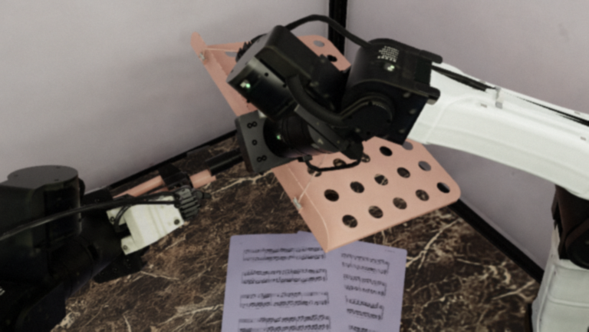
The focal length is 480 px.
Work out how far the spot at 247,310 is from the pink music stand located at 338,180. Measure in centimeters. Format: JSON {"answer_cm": 31.6}
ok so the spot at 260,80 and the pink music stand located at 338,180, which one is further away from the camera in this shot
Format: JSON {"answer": "pink music stand located at 338,180"}
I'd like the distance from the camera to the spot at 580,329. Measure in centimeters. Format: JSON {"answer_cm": 56.7}
